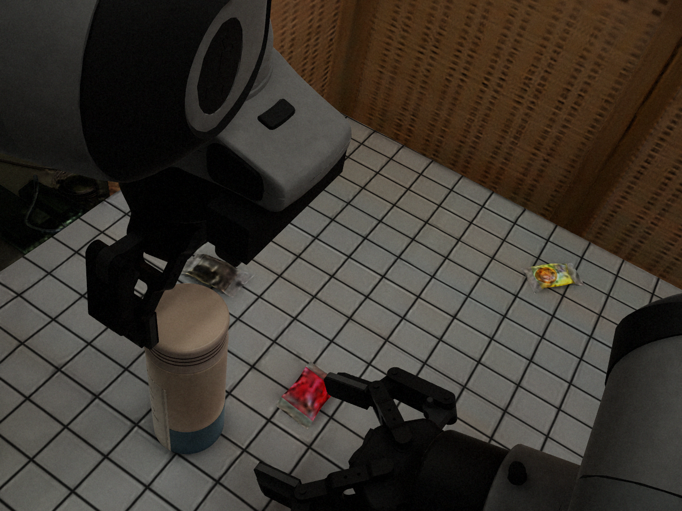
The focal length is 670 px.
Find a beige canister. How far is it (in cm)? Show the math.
Pixel: (176, 403)
Edges: (150, 403), (225, 398)
Size in pixels = √((225 − 150)² + (403 − 398)²) = 75 px
Physical size ≈ 6.2 cm
Depth = focal length × physical size ÷ size in pixels = 670 × 6.2 ÷ 75 = 55.4 cm
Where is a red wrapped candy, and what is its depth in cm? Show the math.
Pixel: (307, 399)
Edges: (293, 383), (322, 406)
Size in pixels = √((322 − 293)² + (406 − 383)²) = 37 px
Physical size ≈ 3.7 cm
Depth = focal length × physical size ÷ size in pixels = 670 × 3.7 ÷ 37 = 67.0 cm
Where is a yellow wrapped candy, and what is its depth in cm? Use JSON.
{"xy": [552, 275], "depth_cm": 81.2}
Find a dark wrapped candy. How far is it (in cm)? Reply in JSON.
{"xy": [213, 276], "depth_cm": 73.0}
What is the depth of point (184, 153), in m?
0.22
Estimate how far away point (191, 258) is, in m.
0.75
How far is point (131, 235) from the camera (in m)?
0.37
